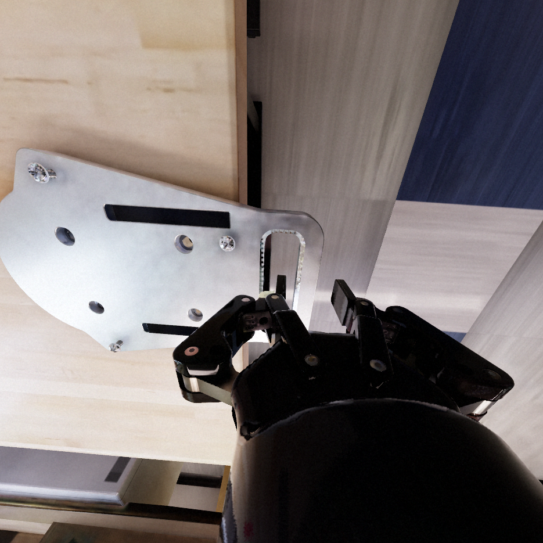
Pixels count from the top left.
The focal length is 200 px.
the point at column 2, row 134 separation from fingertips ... 10.3 in
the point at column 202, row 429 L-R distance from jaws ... Left 5.9 in
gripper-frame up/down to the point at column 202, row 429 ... Down 11.0 in
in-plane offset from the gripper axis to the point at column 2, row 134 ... Left 9.3 in, up 4.3 in
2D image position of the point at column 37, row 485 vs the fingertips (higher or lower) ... Lower
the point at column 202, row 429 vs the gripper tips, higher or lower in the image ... Lower
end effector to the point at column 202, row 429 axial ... 0.8 in
